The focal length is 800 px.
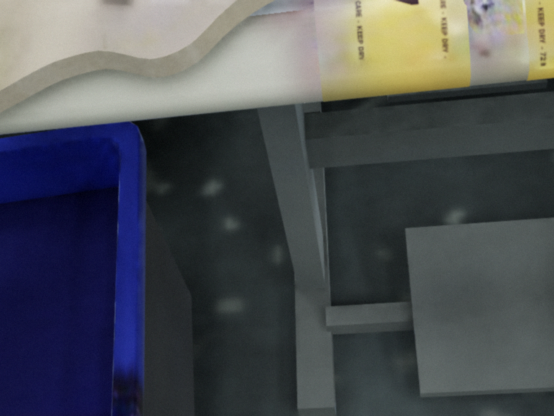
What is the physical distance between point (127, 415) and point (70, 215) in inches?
12.82

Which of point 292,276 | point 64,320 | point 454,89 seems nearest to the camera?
point 64,320

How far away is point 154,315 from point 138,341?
21.0 cm

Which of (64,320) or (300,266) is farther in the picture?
(300,266)

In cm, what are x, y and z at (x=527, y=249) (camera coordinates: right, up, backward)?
(34.3, -5.7, -110.1)

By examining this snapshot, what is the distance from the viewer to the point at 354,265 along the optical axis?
1232 mm

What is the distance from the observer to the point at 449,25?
1.455ft

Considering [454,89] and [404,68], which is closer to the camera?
[404,68]

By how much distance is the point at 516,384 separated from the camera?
1.05 metres

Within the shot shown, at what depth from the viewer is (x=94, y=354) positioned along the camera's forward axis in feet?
2.81

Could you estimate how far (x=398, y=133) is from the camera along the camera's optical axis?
0.95m

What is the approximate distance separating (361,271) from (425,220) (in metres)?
0.13

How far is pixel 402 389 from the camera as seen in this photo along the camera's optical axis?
1.11 m

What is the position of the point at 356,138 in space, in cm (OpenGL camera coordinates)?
(9.6, 8.4, -95.9)

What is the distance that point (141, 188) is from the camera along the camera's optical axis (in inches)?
34.02

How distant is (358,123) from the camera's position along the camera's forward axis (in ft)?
3.16

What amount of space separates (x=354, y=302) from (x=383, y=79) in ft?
2.55

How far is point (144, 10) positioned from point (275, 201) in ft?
2.91

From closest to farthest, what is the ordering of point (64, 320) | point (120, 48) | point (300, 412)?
1. point (120, 48)
2. point (64, 320)
3. point (300, 412)

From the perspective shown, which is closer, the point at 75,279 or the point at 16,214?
the point at 75,279

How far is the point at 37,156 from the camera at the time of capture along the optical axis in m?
0.92

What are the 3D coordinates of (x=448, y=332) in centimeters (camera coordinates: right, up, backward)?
(23.1, -16.8, -107.9)

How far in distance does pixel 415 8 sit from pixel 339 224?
84.3 cm
